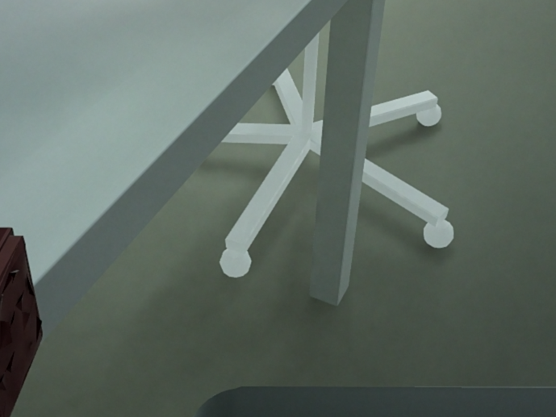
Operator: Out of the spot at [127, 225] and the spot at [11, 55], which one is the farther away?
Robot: the spot at [11, 55]
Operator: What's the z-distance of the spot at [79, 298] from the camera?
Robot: approximately 25.2 cm
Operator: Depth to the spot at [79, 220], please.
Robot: approximately 24.6 cm
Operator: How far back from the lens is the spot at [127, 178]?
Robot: approximately 26.2 cm
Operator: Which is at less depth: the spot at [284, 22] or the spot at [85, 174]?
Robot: the spot at [85, 174]
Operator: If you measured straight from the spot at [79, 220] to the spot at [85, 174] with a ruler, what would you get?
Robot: approximately 2.4 cm
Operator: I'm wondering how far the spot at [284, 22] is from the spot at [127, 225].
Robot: approximately 13.4 cm
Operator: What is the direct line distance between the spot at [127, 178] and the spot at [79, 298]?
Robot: approximately 4.5 cm
